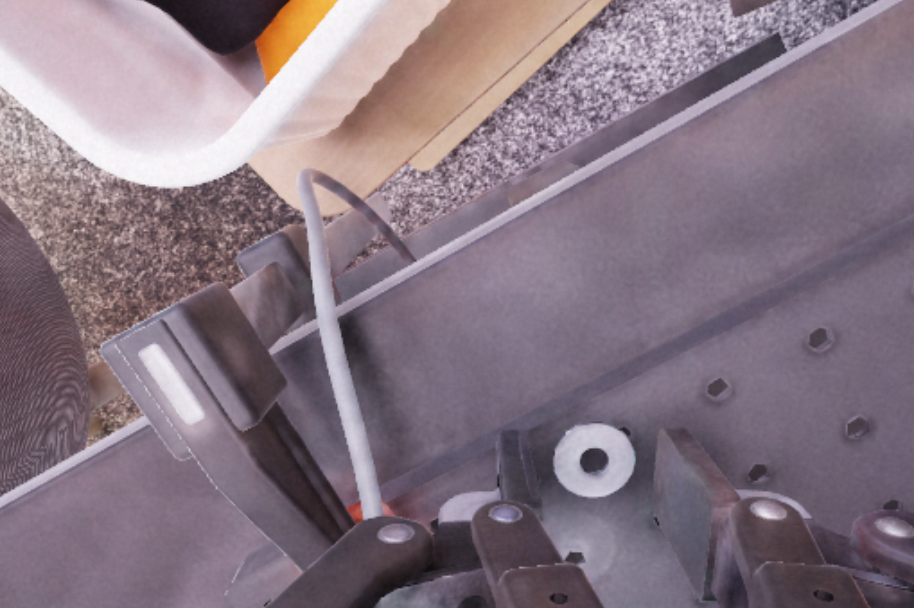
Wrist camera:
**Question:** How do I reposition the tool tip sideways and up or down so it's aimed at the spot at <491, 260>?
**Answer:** Left by 1 inch / up by 2 inches.

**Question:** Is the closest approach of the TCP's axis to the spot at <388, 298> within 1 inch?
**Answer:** Nope.

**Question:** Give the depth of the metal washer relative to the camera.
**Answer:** 7 inches.

